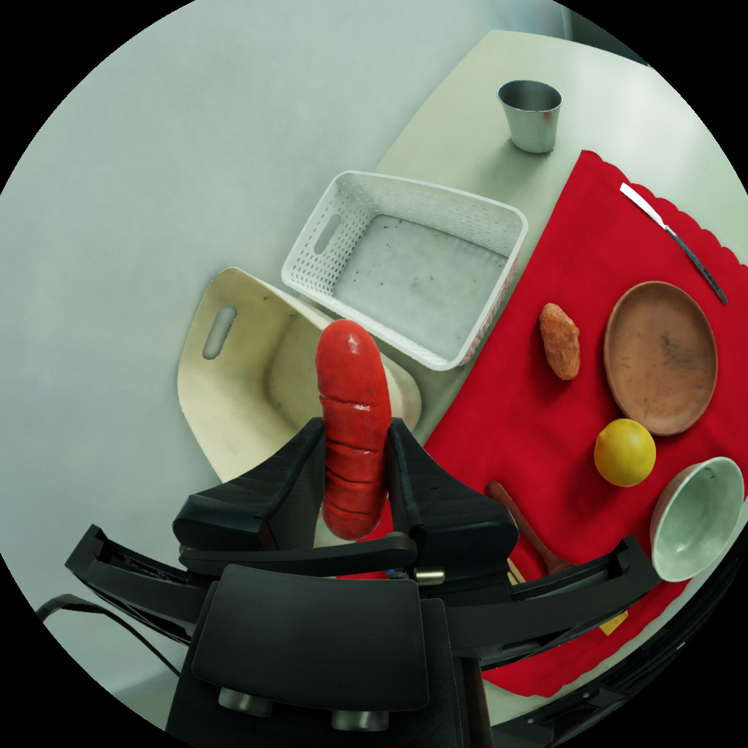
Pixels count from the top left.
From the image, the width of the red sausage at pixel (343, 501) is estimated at 0.023 metres.
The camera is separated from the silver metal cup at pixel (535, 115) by 0.176 metres.
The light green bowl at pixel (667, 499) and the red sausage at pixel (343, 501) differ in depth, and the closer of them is the red sausage.
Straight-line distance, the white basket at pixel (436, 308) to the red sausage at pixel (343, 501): 0.239 metres.
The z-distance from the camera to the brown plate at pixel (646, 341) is 0.185 metres.
